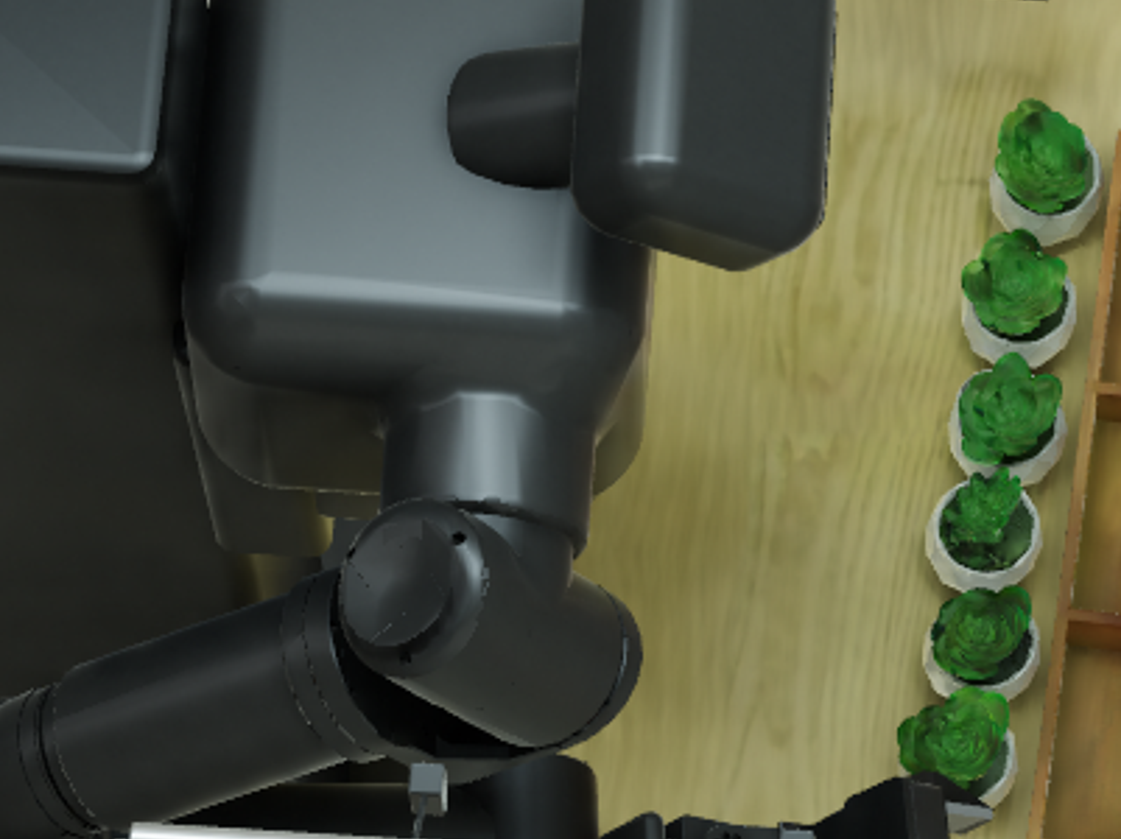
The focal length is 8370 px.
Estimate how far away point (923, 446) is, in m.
4.589
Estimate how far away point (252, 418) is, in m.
3.990
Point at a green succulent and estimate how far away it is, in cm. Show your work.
Position in the image: (1002, 306)
Endpoints: (965, 296), (1076, 296)
Size in the image = 1076 − 965 = 111 px
Real size ≈ 6.1 cm
Depth = focal length × real size / size in the image = 8370 × 6.1 / 111 = 460.0 cm
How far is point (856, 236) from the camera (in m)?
4.622
